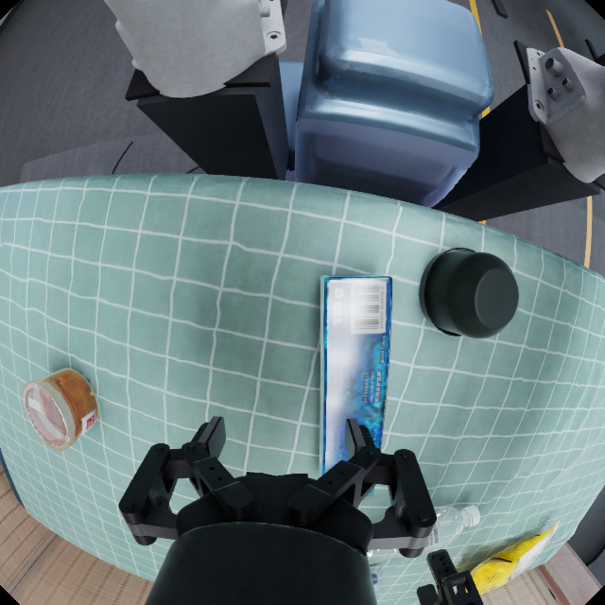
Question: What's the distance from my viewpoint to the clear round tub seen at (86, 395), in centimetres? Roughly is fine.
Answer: 25 centimetres

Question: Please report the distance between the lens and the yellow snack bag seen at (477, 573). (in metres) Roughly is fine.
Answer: 0.25 metres

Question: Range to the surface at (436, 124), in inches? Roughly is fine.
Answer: 12 inches

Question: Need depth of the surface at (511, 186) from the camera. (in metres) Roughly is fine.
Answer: 0.35 metres

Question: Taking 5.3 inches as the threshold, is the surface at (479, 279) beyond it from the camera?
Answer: yes

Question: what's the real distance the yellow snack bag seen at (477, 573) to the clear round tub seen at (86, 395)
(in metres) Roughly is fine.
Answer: 0.63 metres

